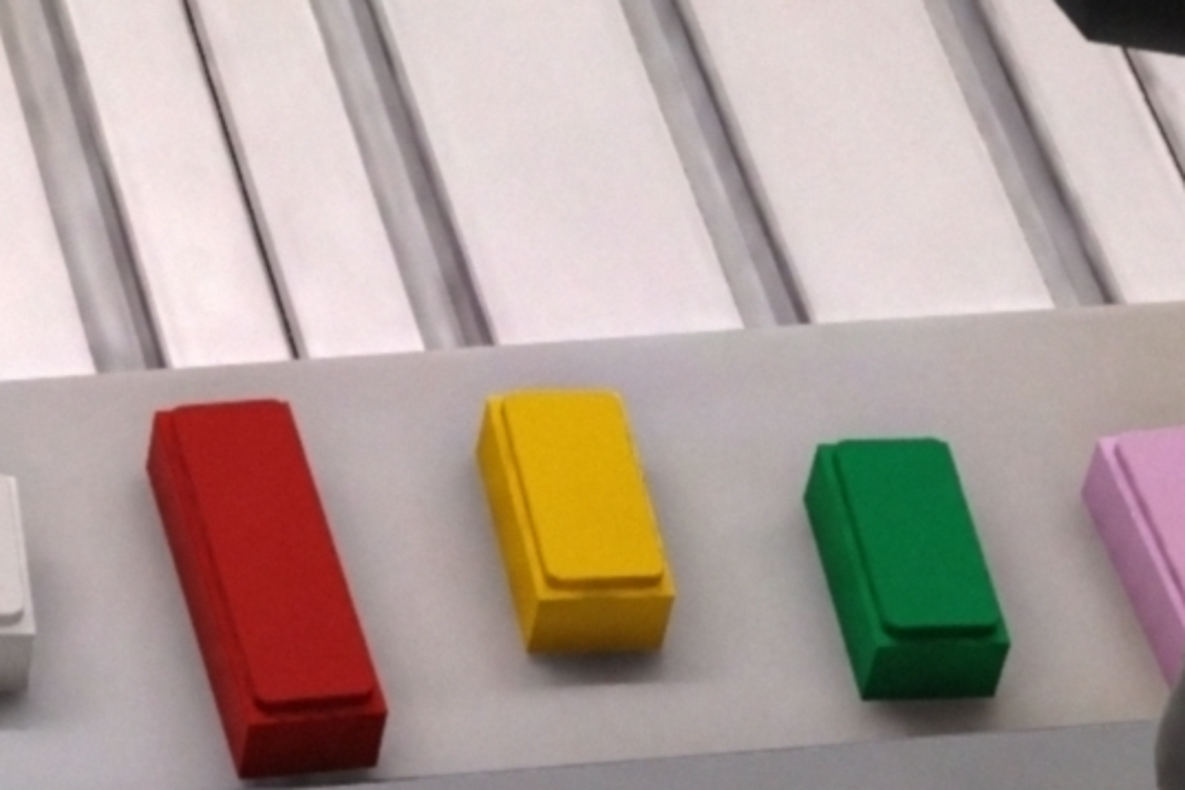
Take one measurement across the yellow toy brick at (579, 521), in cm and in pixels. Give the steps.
Actual span ≈ 1.8 cm
Opposite edges: (498, 542), (650, 504)
Span in pixels = sqrt((650 - 498)^2 + (542 - 504)^2) = 157 px
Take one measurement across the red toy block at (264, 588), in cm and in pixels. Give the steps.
Actual span ≈ 1.9 cm
Opposite edges: (187, 612), (341, 566)
Span in pixels = sqrt((341 - 187)^2 + (612 - 566)^2) = 161 px
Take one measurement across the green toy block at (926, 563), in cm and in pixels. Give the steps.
Actual span ≈ 1.8 cm
Opposite edges: (830, 592), (981, 548)
Span in pixels = sqrt((981 - 830)^2 + (592 - 548)^2) = 157 px
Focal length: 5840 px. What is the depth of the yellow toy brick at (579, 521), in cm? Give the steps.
Depth = focal length * actual span / span in pixels = 5840 * 1.8 / 157 = 67.0 cm
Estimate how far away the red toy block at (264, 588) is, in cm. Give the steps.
Depth = focal length * actual span / span in pixels = 5840 * 1.9 / 161 = 68.9 cm
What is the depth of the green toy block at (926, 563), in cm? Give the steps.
Depth = focal length * actual span / span in pixels = 5840 * 1.8 / 157 = 67.0 cm
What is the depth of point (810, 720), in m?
0.658
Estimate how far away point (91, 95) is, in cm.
71.4
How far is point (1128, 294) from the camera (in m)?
0.715
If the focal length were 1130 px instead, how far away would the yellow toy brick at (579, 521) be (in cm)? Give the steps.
Depth = focal length * actual span / span in pixels = 1130 * 1.8 / 157 = 13.0 cm
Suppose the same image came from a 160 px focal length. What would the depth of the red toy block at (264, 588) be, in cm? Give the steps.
Depth = focal length * actual span / span in pixels = 160 * 1.9 / 161 = 1.9 cm
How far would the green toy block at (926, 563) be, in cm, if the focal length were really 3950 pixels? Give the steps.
Depth = focal length * actual span / span in pixels = 3950 * 1.8 / 157 = 45.3 cm
